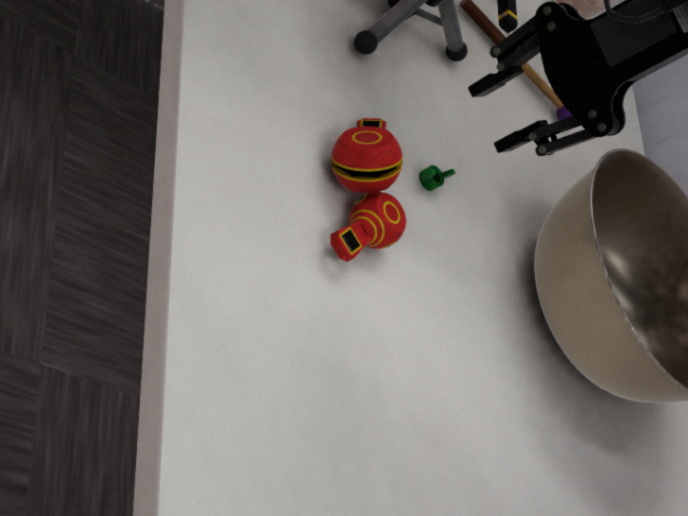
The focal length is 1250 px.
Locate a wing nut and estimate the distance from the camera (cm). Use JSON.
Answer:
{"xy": [434, 180], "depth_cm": 98.6}

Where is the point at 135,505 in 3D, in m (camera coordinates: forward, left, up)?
(0.687, 0.114, -0.135)

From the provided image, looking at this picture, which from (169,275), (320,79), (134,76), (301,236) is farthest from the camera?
(134,76)

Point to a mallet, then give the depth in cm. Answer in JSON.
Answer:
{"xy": [480, 20], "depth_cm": 113.6}

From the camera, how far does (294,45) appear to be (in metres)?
0.927

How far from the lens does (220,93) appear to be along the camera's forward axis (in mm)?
844

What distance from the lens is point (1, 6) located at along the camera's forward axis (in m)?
1.761

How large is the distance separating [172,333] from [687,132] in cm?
73.2

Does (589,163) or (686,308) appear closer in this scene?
(686,308)

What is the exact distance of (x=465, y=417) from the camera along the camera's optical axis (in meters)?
0.902

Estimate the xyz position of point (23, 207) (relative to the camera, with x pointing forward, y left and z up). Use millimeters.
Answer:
(1650, 422, 67)

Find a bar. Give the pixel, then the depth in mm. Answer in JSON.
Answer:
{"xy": [510, 14], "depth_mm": 918}

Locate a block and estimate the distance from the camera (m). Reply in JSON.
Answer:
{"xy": [365, 166], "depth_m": 0.867}

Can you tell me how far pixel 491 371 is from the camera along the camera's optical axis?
94.8 centimetres

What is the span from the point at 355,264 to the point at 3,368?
2.588 ft

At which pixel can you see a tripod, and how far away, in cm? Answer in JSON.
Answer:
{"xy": [403, 0], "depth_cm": 99.2}

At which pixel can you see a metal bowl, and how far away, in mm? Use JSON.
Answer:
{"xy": [621, 252], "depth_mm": 1129}

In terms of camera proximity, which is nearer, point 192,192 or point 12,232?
point 192,192

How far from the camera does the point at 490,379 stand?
943 millimetres

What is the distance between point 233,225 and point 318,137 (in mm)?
133

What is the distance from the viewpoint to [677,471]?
1.095m

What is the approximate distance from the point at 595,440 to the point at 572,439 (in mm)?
35

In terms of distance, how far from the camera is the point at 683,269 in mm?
1120
